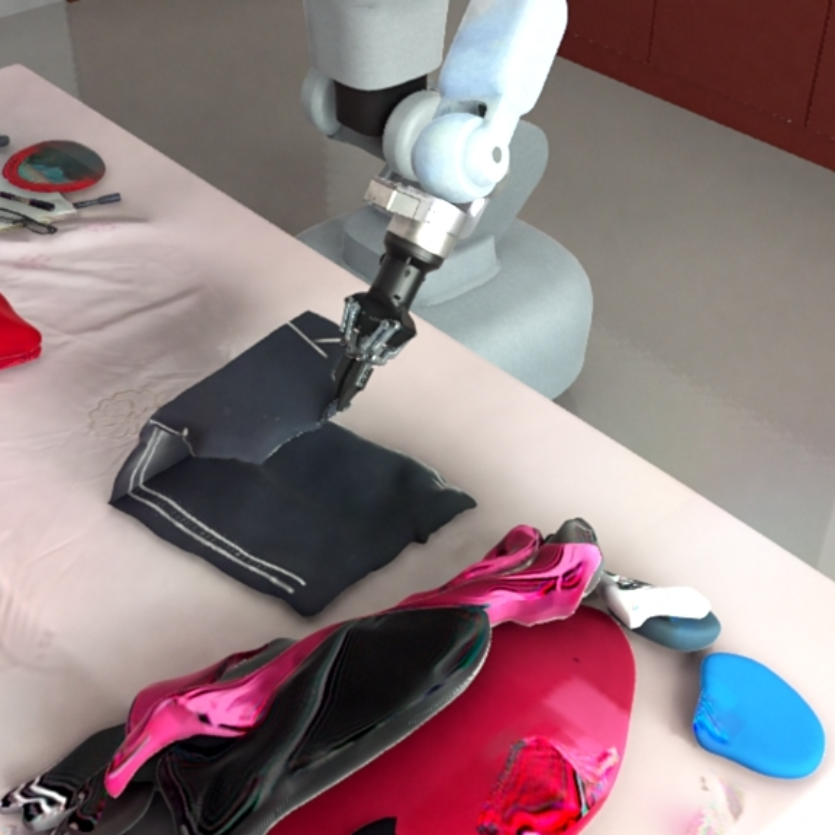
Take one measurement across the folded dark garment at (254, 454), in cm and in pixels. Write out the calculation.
Real size ≈ 28.7 cm
Endpoints: (198, 382), (355, 583)
Size in the image = √((355 − 198)² + (583 − 382)²) = 255 px
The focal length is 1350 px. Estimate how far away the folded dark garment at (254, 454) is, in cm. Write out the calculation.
Distance = focal length × real size ÷ size in the image = 1350 × 28.7 ÷ 255 = 151.9 cm
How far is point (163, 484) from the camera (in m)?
1.619
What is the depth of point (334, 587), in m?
1.473
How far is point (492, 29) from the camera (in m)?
1.463
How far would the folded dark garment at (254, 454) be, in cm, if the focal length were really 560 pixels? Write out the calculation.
Distance = focal length × real size ÷ size in the image = 560 × 28.7 ÷ 255 = 63.0 cm
